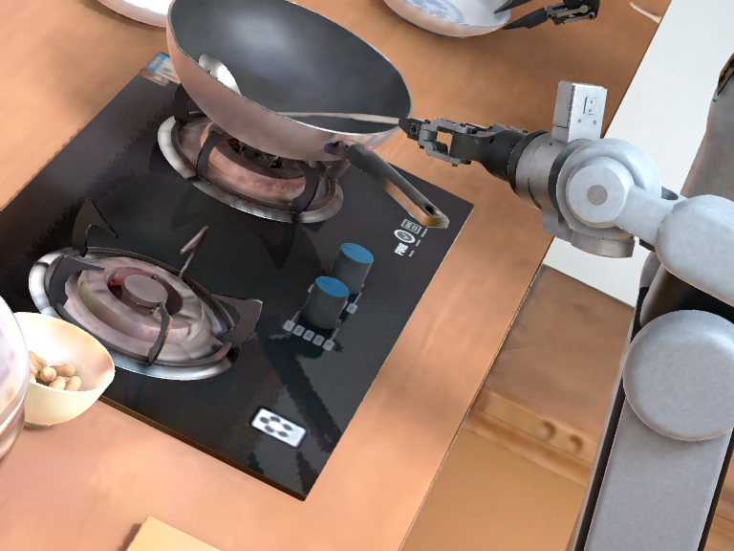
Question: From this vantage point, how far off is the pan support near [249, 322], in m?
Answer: 2.70 meters

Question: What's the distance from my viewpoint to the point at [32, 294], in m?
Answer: 2.66 meters

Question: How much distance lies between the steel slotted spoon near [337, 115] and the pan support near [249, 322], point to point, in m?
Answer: 0.38 meters

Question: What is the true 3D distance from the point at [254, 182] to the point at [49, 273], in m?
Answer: 0.38 meters

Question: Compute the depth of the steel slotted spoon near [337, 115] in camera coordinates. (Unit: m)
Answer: 2.99 meters

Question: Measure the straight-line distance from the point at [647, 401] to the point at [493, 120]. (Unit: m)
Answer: 0.58 meters

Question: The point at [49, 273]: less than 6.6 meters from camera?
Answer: yes

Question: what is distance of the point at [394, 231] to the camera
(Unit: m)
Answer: 3.07 meters

